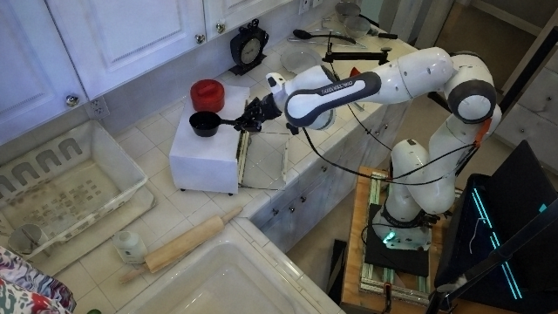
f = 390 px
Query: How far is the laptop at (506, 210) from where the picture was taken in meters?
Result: 1.24 m
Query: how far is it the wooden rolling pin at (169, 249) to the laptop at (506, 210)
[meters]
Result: 1.08 m
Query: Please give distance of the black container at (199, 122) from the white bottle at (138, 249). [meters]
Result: 0.44 m
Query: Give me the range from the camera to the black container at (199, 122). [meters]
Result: 1.29 m
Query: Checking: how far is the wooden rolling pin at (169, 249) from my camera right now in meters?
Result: 1.21 m
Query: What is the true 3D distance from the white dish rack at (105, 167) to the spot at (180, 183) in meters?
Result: 0.29 m
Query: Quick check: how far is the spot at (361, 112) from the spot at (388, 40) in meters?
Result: 0.58 m
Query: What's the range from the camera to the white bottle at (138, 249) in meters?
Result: 1.16 m
